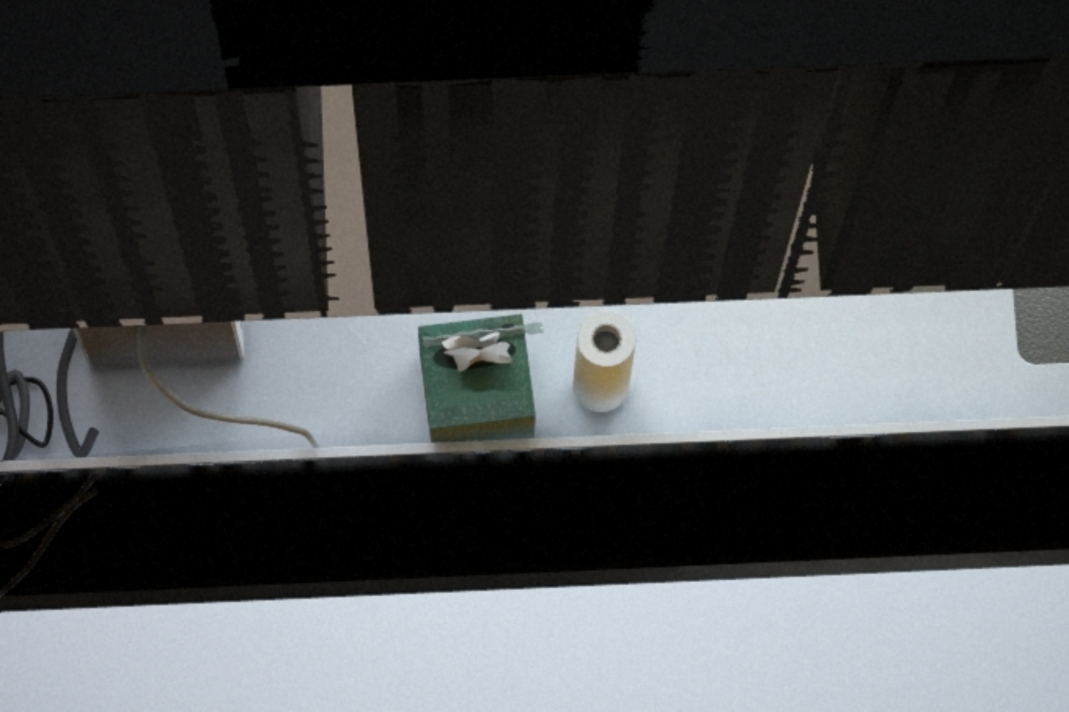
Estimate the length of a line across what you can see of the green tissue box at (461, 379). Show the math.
Real size ≈ 11.9 cm
Edges: (422, 381), (531, 376)
Size in pixels = √((531 - 422)² + (381 - 376)²) = 109 px
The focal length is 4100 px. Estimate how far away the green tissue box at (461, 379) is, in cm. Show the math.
Distance = focal length × real size / size in pixels = 4100 × 11.9 / 109 = 447.6 cm
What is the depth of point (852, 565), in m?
5.42
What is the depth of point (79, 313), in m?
3.85
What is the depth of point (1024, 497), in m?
4.97
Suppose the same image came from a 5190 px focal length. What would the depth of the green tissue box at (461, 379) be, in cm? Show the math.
Distance = focal length × real size / size in pixels = 5190 × 11.9 / 109 = 566.6 cm
